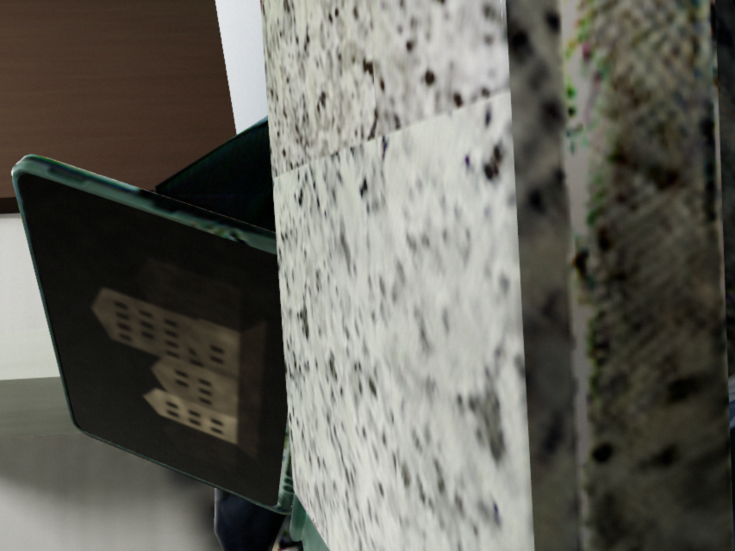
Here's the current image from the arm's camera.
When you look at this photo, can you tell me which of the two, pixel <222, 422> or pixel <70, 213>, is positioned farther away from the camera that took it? pixel <222, 422>
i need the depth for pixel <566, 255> 7.6 cm
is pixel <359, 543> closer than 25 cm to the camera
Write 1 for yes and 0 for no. 1
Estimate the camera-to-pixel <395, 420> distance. 11.6 cm
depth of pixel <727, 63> 13.5 cm
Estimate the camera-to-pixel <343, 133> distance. 13.3 cm
